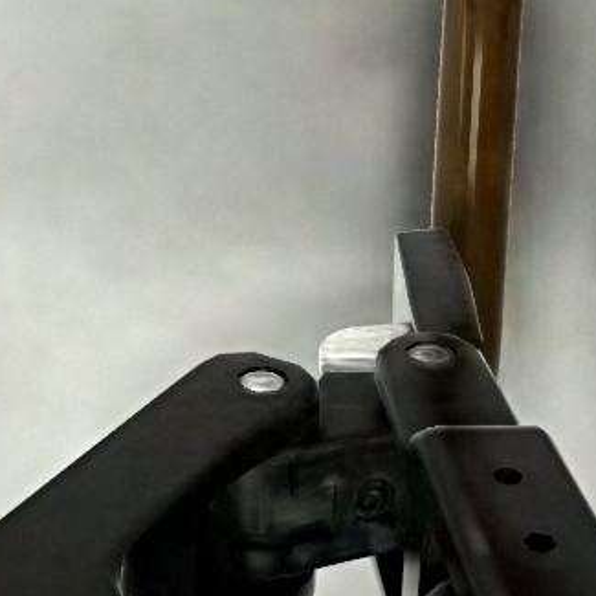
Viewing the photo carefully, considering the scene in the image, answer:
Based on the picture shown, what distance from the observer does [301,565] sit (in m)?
0.126

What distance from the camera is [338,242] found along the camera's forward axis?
0.605 feet

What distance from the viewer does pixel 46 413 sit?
0.634 ft

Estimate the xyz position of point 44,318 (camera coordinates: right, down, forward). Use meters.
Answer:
(-0.040, 0.003, 0.186)

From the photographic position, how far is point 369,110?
0.175 meters

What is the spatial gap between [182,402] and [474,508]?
0.035 meters

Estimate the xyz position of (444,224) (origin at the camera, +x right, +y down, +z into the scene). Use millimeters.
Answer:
(22, -11, 173)

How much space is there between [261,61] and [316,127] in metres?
0.013

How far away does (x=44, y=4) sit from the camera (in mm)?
164

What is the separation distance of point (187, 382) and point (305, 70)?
67mm

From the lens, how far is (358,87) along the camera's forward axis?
173mm

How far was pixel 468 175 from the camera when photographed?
16.9cm

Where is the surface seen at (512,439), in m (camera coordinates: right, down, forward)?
(0.019, 0.012, 0.104)

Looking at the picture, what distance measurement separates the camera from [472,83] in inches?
6.41

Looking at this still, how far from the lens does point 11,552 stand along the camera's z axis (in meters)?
0.095
